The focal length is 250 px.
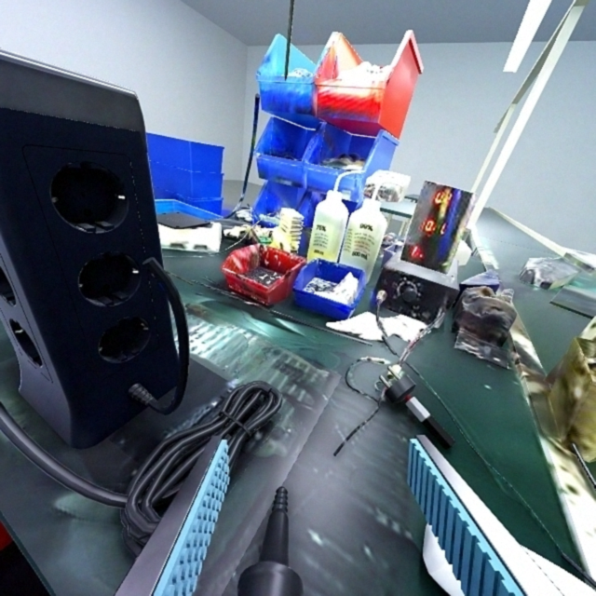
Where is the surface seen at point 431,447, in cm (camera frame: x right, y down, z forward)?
(5.7, 6.4, 10.7)

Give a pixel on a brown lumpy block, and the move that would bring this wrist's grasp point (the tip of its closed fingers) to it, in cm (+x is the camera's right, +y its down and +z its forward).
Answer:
[474, 306], offset (28.7, -5.9, 29.1)

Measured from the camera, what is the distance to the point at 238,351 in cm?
29.6

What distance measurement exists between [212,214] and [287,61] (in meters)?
0.998

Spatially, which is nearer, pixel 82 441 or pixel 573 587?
pixel 573 587

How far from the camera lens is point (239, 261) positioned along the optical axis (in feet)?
1.448

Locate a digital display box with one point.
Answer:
[449,209]

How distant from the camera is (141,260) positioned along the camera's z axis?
0.576 feet

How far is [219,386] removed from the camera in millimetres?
248

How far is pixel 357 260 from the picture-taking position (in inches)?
19.30

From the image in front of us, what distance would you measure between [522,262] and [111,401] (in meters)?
1.457

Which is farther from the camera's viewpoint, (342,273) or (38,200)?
(342,273)

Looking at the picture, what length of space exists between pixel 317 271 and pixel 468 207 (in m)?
0.263

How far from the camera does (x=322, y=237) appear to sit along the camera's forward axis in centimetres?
53.2

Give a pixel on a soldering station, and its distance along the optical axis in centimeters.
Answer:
[404,284], 41.6 centimeters

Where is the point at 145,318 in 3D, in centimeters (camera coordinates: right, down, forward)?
(-12.0, 1.6, 19.5)

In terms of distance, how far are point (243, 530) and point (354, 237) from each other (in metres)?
0.436

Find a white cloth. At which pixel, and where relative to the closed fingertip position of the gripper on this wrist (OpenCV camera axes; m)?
(362,321), offset (0.088, -0.038, 0.249)

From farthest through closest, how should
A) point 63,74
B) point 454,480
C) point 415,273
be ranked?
1. point 415,273
2. point 63,74
3. point 454,480

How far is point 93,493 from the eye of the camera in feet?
0.469

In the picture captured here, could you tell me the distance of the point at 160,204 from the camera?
1.176m
